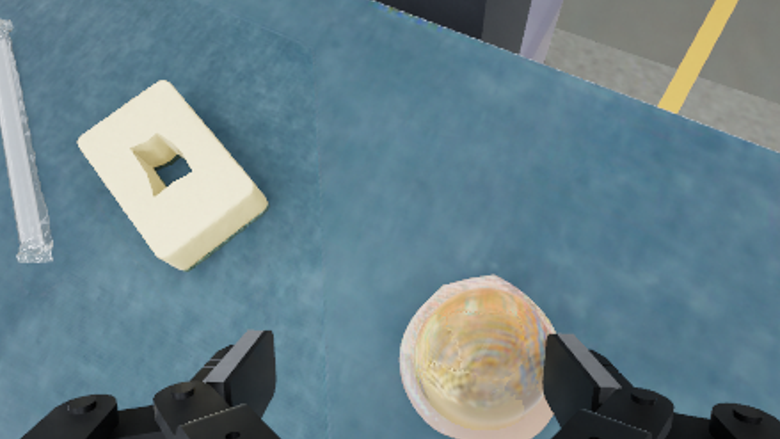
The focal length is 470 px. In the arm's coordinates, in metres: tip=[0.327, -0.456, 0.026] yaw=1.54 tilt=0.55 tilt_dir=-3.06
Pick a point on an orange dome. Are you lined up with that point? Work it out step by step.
Orange dome: pixel (494, 386)
Going straight down, the gripper lands at: (420, 376)
Error right in the picture ~ 0.035 m
Error up in the picture ~ -0.007 m
Picture right, in the arm's axes = (cos(yaw), sin(yaw)) = (cos(1.54), sin(1.54)) = (0.031, 1.000)
Picture up, in the arm's axes = (-sin(yaw), cos(yaw)) = (-1.000, 0.031)
Move = error right * picture right + error up * picture up = 0.035 * (0.031, 1.000) + (-0.007) * (-1.000, 0.031) = (0.008, 0.035) m
Goal = tip + move = (0.327, -0.456) + (0.008, 0.035) = (0.335, -0.421) m
Distance to move = sqrt(0.008**2 + 0.035**2) = 0.036 m
Lined up (within 0.02 m)? 0.036 >= 0.02, so no
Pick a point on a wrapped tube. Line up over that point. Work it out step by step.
Wrapped tube: pixel (36, 230)
Going straight down, the gripper lands at: (420, 376)
Error right in the picture ~ -0.248 m
Error up in the picture ~ 0.091 m
Picture right, in the arm's axes = (cos(yaw), sin(yaw)) = (cos(1.54), sin(1.54)) = (0.031, 1.000)
Picture up, in the arm's axes = (-sin(yaw), cos(yaw)) = (-1.000, 0.031)
Move = error right * picture right + error up * picture up = -0.248 * (0.031, 1.000) + 0.091 * (-1.000, 0.031) = (-0.099, -0.245) m
Goal = tip + move = (0.327, -0.456) + (-0.099, -0.245) = (0.228, -0.701) m
Distance to move = sqrt((-0.099)**2 + (-0.245)**2) = 0.264 m
Lined up before the move (within 0.02 m)? 0.264 >= 0.02, so no
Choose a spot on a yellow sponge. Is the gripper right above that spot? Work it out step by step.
Yellow sponge: pixel (151, 132)
Going straight down, the gripper lands at: (420, 376)
Error right in the picture ~ -0.168 m
Error up in the picture ~ 0.148 m
Picture right, in the arm's axes = (cos(yaw), sin(yaw)) = (cos(1.54), sin(1.54)) = (0.031, 1.000)
Picture up, in the arm's axes = (-sin(yaw), cos(yaw)) = (-1.000, 0.031)
Move = error right * picture right + error up * picture up = -0.168 * (0.031, 1.000) + 0.148 * (-1.000, 0.031) = (-0.153, -0.163) m
Goal = tip + move = (0.327, -0.456) + (-0.153, -0.163) = (0.174, -0.619) m
Distance to move = sqrt((-0.153)**2 + (-0.163)**2) = 0.224 m
Lined up (within 0.02 m)? 0.224 >= 0.02, so no
